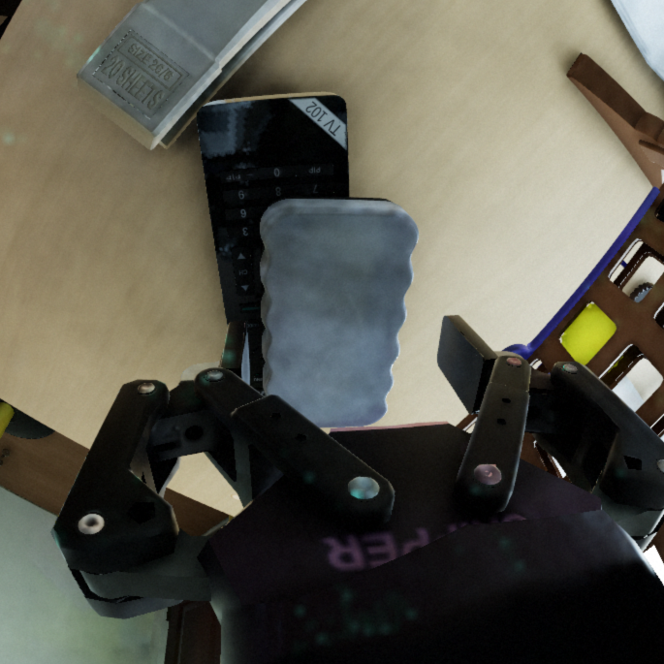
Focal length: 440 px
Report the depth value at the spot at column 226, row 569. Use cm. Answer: 6.5
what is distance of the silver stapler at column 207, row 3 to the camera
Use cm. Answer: 9.7
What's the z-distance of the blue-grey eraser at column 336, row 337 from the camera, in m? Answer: 0.177
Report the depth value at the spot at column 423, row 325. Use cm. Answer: 23.6
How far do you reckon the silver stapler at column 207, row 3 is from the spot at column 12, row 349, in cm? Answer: 21.6
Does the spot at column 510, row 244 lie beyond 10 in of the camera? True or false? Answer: false
